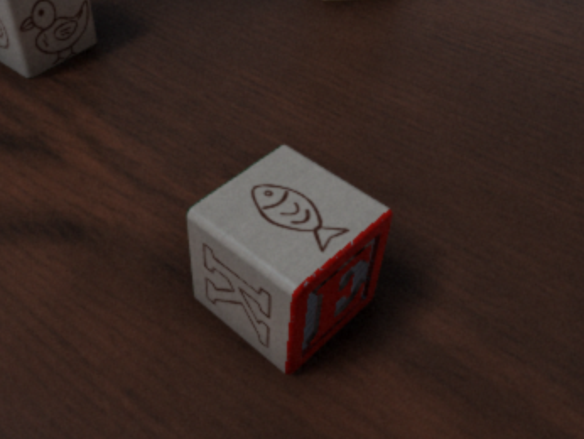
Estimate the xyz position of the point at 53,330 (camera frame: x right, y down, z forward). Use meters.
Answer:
(-0.055, 0.025, 0.144)

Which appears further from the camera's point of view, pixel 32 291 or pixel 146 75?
pixel 146 75

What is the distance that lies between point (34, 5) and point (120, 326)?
0.112 m

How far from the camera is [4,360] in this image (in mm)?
138

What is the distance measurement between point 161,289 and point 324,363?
43 millimetres

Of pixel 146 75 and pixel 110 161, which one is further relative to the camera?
pixel 146 75

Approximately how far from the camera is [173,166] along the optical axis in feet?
0.606

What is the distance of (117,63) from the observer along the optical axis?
21.9 centimetres

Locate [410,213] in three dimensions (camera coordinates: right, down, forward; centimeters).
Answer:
(3.1, -0.2, 17.6)

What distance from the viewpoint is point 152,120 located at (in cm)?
19.9

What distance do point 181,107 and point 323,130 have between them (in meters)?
0.045

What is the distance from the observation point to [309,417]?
0.134 metres

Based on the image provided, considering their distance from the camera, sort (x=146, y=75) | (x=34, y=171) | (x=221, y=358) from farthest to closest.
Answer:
(x=146, y=75) → (x=34, y=171) → (x=221, y=358)

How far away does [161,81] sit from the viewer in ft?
0.698

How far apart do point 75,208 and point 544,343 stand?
0.393 feet

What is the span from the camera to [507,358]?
0.147 m

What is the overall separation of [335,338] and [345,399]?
0.049 feet

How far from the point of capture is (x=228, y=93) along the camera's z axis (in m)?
0.210

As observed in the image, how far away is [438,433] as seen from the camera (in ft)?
0.439

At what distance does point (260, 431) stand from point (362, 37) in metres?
0.153

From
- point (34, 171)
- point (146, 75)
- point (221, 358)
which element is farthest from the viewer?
point (146, 75)

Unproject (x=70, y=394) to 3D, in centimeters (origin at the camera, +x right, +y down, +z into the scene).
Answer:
(-4.7, 3.7, 13.4)
